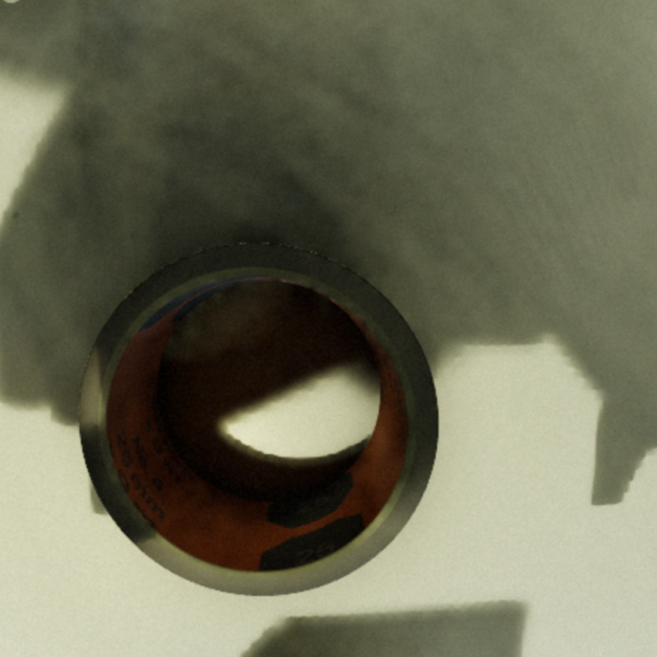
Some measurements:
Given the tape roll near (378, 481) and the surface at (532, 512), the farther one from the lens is the surface at (532, 512).
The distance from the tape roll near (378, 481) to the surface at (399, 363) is 20 mm.
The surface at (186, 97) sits 87 mm from the camera.
